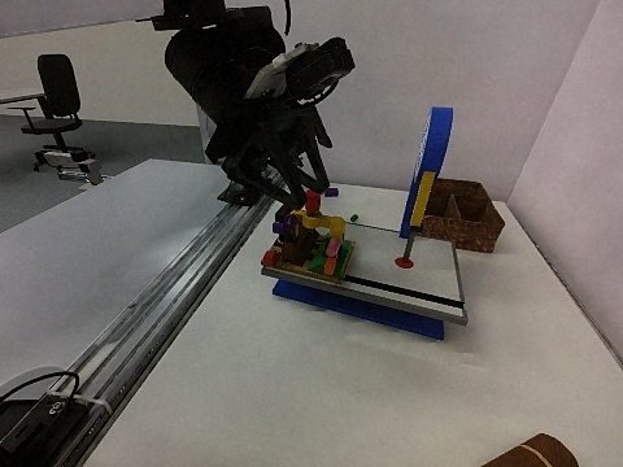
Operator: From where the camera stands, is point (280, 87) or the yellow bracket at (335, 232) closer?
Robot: point (280, 87)
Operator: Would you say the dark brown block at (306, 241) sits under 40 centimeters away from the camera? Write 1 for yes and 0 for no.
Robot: 0
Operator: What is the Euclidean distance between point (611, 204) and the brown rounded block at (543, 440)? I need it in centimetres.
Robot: 47.9 centimeters
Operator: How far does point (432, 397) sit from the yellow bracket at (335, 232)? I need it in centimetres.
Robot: 27.8 centimeters
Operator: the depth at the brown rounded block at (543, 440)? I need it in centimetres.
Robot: 35.7 centimeters
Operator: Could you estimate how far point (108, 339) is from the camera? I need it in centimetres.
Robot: 46.7 centimeters
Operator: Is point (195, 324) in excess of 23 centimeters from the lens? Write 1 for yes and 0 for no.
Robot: 1
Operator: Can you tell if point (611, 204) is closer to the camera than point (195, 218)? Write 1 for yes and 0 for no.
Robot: 1
